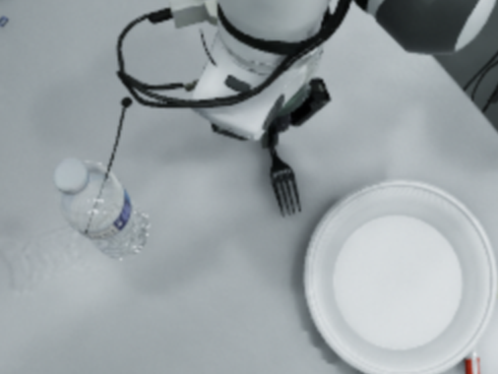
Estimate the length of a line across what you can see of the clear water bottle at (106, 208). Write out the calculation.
True span: about 5.8 cm
Edge pixels: (81, 234), (125, 190)
Span in pixels = sqrt((125 - 81)^2 + (234 - 190)^2) = 62 px
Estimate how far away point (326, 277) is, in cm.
56.6
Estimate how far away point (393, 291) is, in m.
0.564
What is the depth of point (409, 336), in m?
0.546
